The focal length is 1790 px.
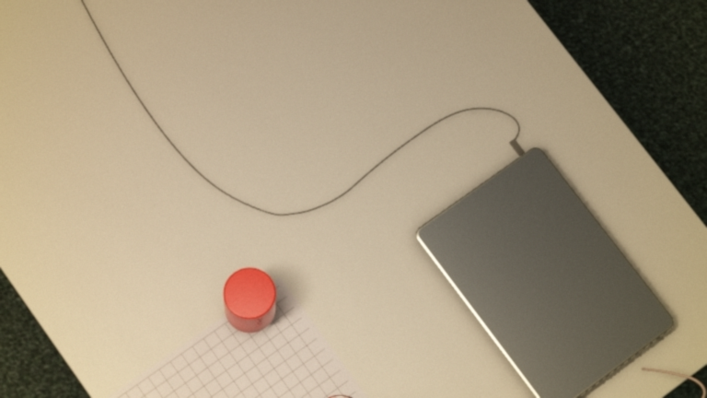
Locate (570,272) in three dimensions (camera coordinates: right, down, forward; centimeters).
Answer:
(28.7, 9.7, 237.8)

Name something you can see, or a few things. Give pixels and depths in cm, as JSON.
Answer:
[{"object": "laptop", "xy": [511, 279], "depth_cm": 237.2}, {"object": "red cylinder", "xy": [244, 300], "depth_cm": 226.4}]

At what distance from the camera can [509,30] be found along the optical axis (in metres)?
2.480

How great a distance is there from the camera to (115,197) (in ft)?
7.840

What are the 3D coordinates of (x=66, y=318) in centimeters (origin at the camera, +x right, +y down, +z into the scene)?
(-37.5, 15.6, 234.4)

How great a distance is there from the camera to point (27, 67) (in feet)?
7.973

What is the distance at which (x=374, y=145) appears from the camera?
2.427 meters

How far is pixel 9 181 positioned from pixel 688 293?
0.917 m

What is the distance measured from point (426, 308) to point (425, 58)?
0.349m

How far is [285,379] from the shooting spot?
7.670ft

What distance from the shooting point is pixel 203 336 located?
2347 mm

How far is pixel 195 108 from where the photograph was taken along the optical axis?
2.428m

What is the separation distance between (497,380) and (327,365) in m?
0.224

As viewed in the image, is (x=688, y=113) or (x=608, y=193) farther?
(x=688, y=113)

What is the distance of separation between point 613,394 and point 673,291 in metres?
0.164

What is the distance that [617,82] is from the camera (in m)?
3.250

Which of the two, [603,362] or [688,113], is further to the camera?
[688,113]
